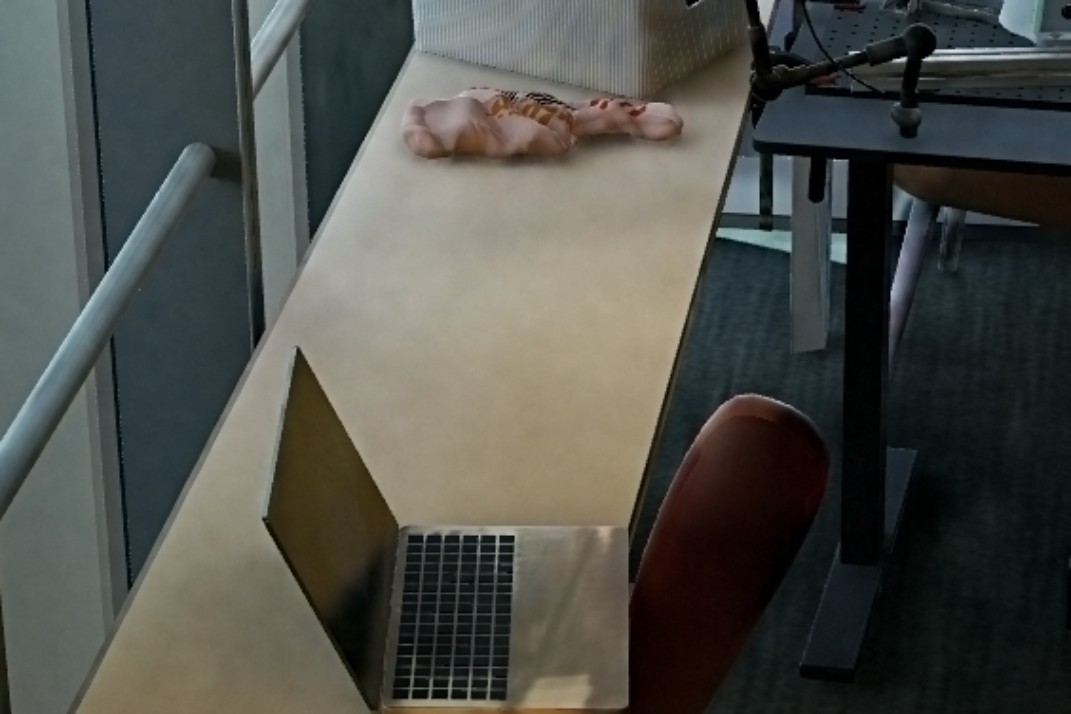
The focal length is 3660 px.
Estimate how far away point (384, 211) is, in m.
4.312
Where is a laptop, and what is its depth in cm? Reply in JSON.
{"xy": [473, 618], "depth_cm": 340.6}
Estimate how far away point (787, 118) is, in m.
4.518
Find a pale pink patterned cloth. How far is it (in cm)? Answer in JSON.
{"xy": [428, 137], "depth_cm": 444.1}
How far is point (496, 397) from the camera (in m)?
3.855
